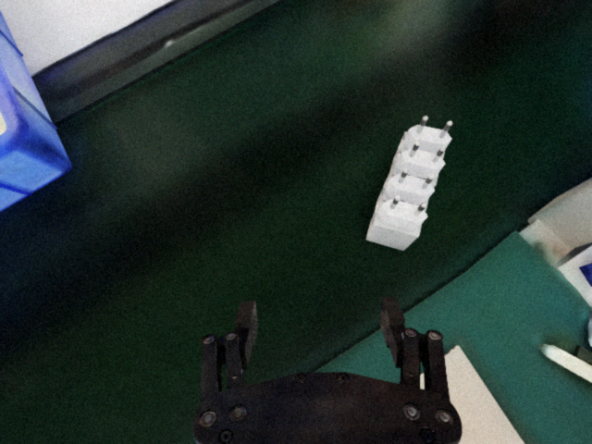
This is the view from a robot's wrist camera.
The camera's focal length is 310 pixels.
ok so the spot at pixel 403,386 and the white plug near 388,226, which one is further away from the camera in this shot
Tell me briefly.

I'd go with the white plug near 388,226.

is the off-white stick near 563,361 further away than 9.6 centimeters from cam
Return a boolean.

True

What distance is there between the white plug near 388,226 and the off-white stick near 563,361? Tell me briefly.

Close to 16.8 centimeters.

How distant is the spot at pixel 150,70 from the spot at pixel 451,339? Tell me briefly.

Straight line: 44.1 centimeters.

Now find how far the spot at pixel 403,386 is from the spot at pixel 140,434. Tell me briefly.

Roughly 25.4 centimeters.

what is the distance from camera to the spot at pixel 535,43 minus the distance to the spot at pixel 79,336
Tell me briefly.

Around 6.3 centimeters deeper.

